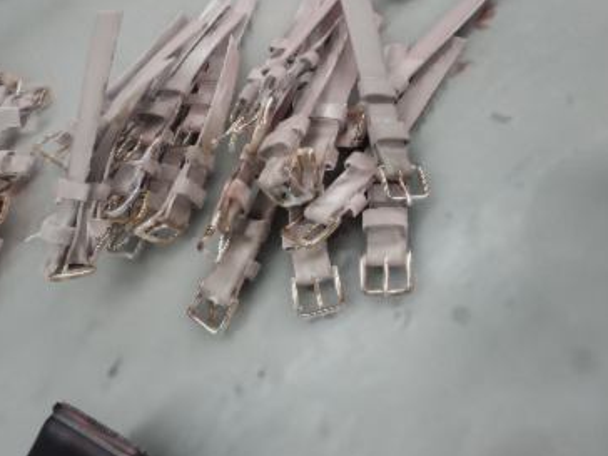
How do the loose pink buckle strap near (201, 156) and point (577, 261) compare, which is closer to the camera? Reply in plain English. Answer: Comparing the loose pink buckle strap near (201, 156) with point (577, 261), the nearer to the camera is point (577, 261).
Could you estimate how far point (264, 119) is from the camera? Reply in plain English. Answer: The picture puts point (264, 119) at a depth of 168 millimeters.
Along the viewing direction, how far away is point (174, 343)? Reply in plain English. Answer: From the lens, point (174, 343) is about 204 millimeters away.
